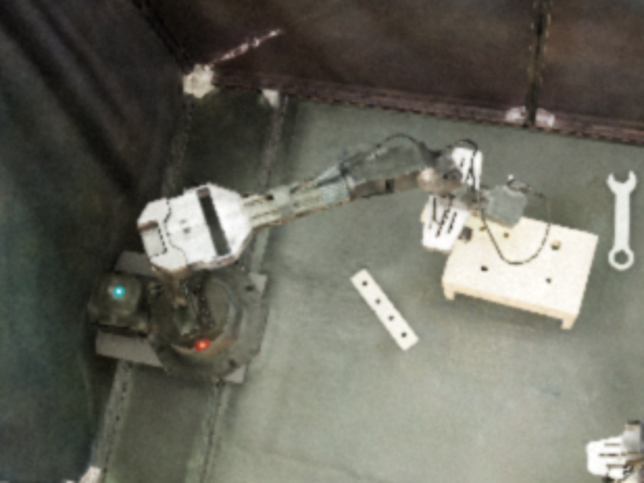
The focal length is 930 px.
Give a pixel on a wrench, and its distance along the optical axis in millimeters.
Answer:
(622, 207), 1509 millimeters

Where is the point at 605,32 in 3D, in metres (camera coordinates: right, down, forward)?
(0.378, -0.278, 1.257)

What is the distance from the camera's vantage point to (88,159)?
4.533 feet

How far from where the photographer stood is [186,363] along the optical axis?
1540mm

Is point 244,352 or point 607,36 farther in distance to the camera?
point 244,352

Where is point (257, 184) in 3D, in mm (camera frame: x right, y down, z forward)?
(-112, -98, 1618)

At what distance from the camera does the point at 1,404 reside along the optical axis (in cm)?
122.5

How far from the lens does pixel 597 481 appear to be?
1.415m

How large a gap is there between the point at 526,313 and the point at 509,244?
6.50 inches

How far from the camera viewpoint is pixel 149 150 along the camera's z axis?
156.1 centimetres

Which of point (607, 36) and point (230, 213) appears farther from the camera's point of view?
point (607, 36)

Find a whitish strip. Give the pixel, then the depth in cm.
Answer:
[369,290], 154.7 cm

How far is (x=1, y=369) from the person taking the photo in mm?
1230

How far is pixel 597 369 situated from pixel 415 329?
0.961 feet

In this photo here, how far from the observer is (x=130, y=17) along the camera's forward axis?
1.442 m

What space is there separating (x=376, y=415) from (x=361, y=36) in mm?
598

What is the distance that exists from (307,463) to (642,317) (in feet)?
1.918

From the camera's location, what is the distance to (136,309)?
1.531 metres
